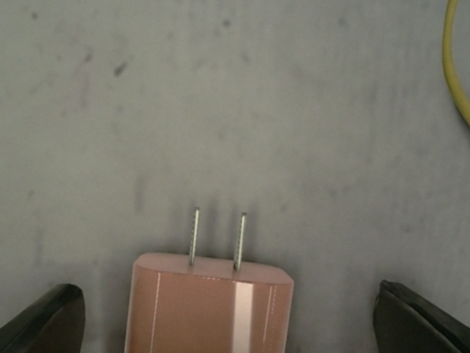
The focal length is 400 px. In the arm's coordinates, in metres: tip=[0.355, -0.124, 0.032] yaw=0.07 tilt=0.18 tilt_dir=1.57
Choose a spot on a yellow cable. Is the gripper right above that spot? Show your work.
Yellow cable: at (459, 91)
Going straight down, the gripper lands at: (226, 313)
Offset right in the picture ≈ 0.069 m
Offset up in the picture ≈ 0.067 m
Picture right, in the arm's axes = (cos(yaw), sin(yaw)) = (cos(0.07), sin(0.07)) = (0.998, 0.070)
Picture up, in the arm's axes = (-sin(yaw), cos(yaw)) = (-0.070, 0.998)
Move = offset right * picture right + offset up * picture up = 0.069 * (0.998, 0.070) + 0.067 * (-0.070, 0.998) = (0.064, 0.072) m
Goal = tip + move = (0.355, -0.124) + (0.064, 0.072) = (0.419, -0.052) m
Distance to move = sqrt(0.064^2 + 0.072^2) = 0.096 m
Lined up (within 0.02 m)? 0.096 >= 0.02, so no
